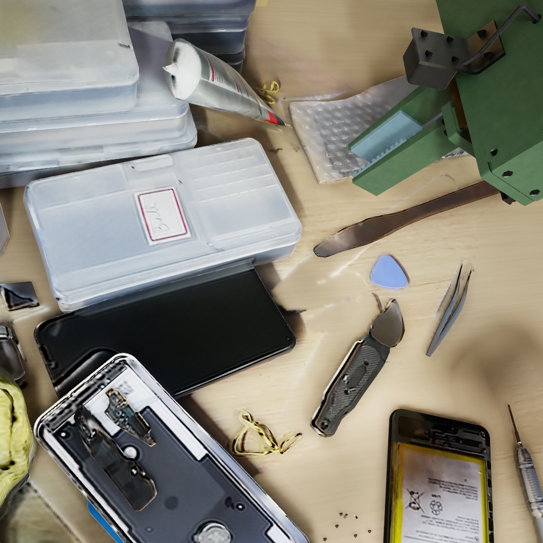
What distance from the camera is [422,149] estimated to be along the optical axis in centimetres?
38.1

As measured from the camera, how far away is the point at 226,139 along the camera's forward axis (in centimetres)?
53.4

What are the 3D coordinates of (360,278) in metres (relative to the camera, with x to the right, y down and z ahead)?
(0.071, 0.005, 0.490)

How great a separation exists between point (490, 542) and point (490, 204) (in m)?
0.290

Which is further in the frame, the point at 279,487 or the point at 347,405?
the point at 347,405

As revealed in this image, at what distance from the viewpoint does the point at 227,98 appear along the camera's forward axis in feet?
1.509

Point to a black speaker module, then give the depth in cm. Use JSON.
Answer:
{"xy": [133, 474], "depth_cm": 36.5}

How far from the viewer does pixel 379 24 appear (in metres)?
0.656

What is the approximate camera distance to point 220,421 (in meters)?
0.411

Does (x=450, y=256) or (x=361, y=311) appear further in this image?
(x=450, y=256)

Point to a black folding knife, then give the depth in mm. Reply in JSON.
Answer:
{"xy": [365, 365], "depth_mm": 444}

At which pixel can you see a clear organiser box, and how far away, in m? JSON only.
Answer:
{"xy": [240, 207], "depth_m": 0.457}

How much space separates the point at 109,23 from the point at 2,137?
108 millimetres

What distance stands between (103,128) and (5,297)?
0.138 metres

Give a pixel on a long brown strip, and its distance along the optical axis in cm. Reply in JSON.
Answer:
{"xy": [390, 225], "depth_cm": 52.1}

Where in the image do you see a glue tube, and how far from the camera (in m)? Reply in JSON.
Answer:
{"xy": [209, 90], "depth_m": 0.444}

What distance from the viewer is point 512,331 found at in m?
0.494

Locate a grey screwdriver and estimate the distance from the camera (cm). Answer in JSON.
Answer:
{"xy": [534, 491], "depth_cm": 41.8}

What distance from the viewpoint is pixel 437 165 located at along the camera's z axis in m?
0.569

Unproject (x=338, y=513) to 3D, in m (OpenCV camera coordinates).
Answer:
(0.043, 0.156, 0.397)

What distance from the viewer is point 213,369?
16.20 inches

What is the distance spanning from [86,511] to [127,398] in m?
0.070

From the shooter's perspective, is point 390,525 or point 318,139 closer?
point 390,525
